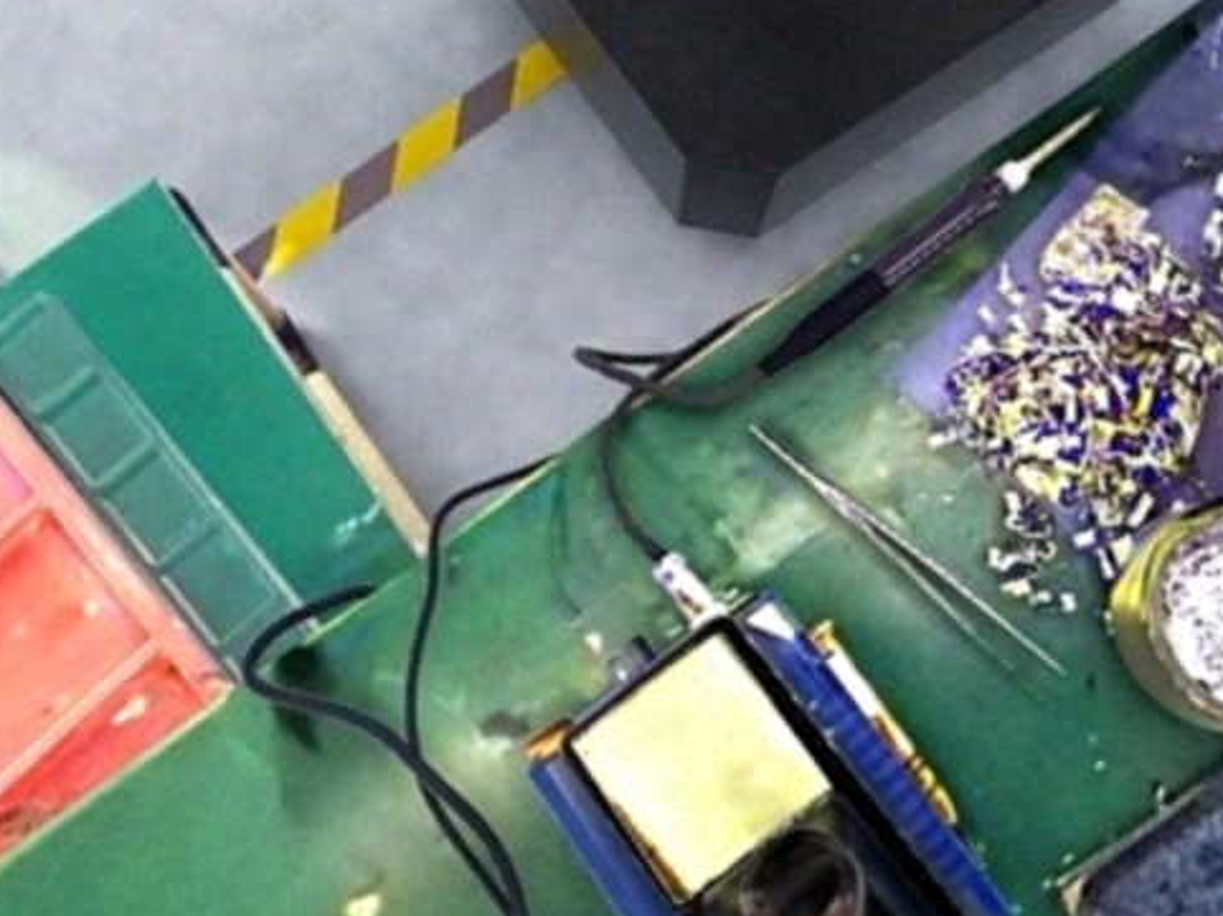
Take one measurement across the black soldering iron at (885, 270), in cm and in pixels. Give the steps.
True size ≈ 20.6 cm
Edge pixels: (754, 367), (1088, 121)
Size in the image = sqrt((1088 - 754)^2 + (367 - 121)^2) = 415 px
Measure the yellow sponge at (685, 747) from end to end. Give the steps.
True size ≈ 7.0 cm
Edge pixels: (642, 687), (756, 847)
Size in the image = sqrt((756 - 642)^2 + (847 - 687)^2) = 196 px
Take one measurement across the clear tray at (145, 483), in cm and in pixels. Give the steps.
True size ≈ 7.1 cm
Edge pixels: (101, 517), (182, 452)
Size in the image = sqrt((182 - 101)^2 + (517 - 452)^2) = 104 px
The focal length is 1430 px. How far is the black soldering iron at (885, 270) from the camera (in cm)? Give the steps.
Distance = focal length * true size / size in the image = 1430 * 20.6 / 415 = 71.0 cm
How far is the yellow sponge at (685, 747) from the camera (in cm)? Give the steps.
Distance = focal length * true size / size in the image = 1430 * 7.0 / 196 = 51.1 cm
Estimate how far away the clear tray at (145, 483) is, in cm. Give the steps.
Distance = focal length * true size / size in the image = 1430 * 7.1 / 104 = 97.6 cm
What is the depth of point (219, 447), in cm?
104.9
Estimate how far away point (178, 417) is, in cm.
105.7
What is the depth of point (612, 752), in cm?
54.7
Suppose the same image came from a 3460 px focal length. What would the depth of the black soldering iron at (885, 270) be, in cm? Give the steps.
Distance = focal length * true size / size in the image = 3460 * 20.6 / 415 = 171.7 cm
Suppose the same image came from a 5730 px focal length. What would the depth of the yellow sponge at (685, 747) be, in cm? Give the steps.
Distance = focal length * true size / size in the image = 5730 * 7.0 / 196 = 204.6 cm
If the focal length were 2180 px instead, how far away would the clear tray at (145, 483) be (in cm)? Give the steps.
Distance = focal length * true size / size in the image = 2180 * 7.1 / 104 = 148.8 cm
